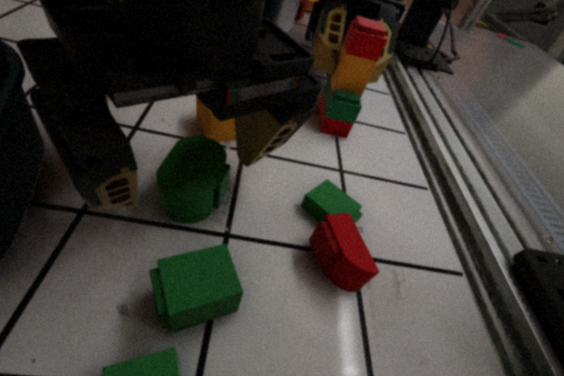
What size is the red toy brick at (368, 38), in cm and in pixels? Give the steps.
Physical span ~ 4.0 cm
Endpoints: (346, 33), (385, 43)
Span in pixels = sqrt((385 - 346)**2 + (43 - 33)**2) = 40 px
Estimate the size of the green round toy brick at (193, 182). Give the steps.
Physical span ~ 6.8 cm
Endpoints: (193, 136), (193, 223)
Span in pixels = 223 - 136 = 87 px
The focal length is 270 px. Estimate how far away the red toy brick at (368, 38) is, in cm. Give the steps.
Distance = focal length * physical span / span in pixels = 270 * 4.0 / 40 = 27.0 cm
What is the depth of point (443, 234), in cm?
25.2
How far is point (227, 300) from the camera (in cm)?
14.5
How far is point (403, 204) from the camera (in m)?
0.266
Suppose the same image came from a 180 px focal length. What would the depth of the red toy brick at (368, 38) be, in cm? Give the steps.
Distance = focal length * physical span / span in pixels = 180 * 4.0 / 40 = 18.0 cm
